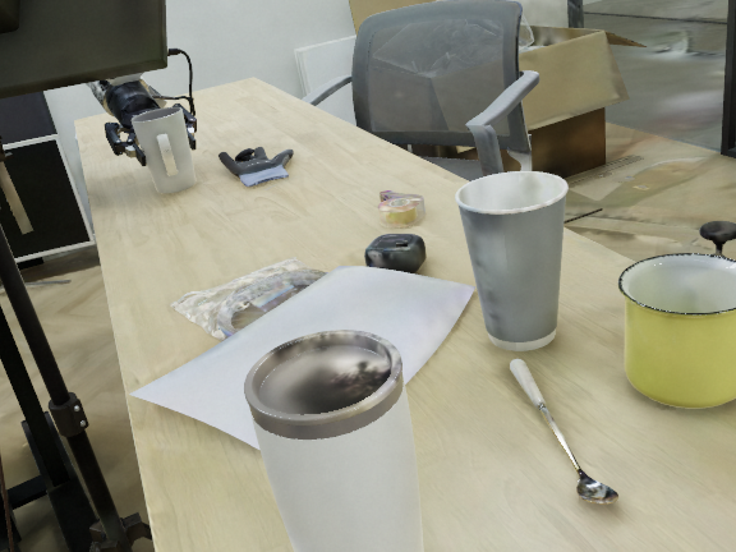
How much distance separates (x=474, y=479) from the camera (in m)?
0.520

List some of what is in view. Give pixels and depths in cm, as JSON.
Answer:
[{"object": "white tumbler", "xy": [358, 507], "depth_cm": 36.6}, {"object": "white mug", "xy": [168, 141], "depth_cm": 116.4}, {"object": "grey cup", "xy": [516, 311], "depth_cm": 63.2}, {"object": "yellow mug", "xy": [702, 340], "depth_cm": 51.9}]

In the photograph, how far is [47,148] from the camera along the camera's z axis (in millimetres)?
2619

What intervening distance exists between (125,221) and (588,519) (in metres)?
0.878

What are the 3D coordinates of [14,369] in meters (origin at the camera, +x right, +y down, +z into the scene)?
(-0.692, 0.184, 1.441)

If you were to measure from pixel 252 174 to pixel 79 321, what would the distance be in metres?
1.469

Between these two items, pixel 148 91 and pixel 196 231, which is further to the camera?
pixel 148 91

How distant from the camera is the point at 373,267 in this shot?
31.98 inches

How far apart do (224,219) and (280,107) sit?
2.258 ft

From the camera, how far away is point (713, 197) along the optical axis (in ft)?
8.380

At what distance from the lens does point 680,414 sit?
1.802ft

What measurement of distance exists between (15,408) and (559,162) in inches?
81.25

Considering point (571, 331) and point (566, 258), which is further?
point (566, 258)

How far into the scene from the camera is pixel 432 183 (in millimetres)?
1079

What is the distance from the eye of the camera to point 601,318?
0.682 metres

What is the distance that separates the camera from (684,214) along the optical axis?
8.111 feet

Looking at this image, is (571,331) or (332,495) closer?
(332,495)

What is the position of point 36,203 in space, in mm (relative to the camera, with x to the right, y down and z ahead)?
(-1209, -263, 2685)
